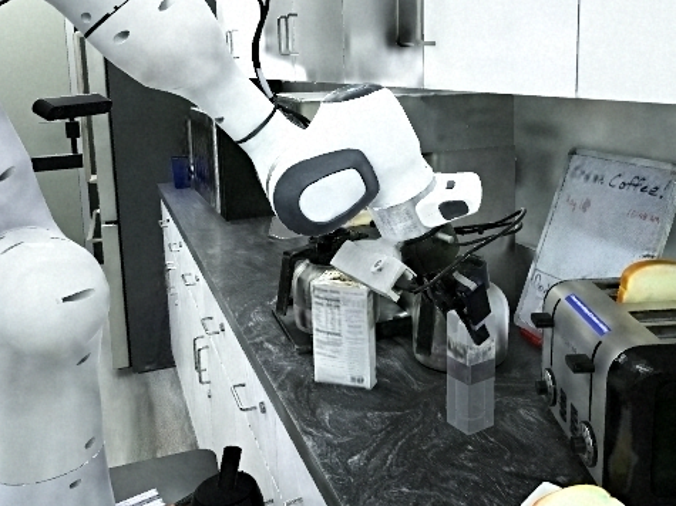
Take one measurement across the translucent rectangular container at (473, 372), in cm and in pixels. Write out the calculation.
Real span ≈ 6.2 cm
Edge pixels: (447, 372), (495, 372)
Span in the image = 495 − 447 = 48 px
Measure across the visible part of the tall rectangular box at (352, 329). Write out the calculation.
Real span ≈ 10.0 cm
Edge pixels: (313, 331), (375, 329)
Span in the image = √((375 − 313)² + (331 − 329)²) = 62 px
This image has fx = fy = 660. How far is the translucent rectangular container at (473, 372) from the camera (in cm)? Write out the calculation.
Depth = focal length × real span / span in the image = 660 × 6.2 / 48 = 85.2 cm
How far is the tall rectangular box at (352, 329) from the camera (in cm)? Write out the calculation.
Depth = focal length × real span / span in the image = 660 × 10.0 / 62 = 106.5 cm
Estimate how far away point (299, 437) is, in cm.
90.1
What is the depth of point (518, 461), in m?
0.826
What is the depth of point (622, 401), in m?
0.703
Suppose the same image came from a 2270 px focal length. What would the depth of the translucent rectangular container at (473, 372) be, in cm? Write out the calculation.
Depth = focal length × real span / span in the image = 2270 × 6.2 / 48 = 293.2 cm
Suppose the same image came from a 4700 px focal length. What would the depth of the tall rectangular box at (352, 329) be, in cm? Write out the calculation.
Depth = focal length × real span / span in the image = 4700 × 10.0 / 62 = 758.1 cm
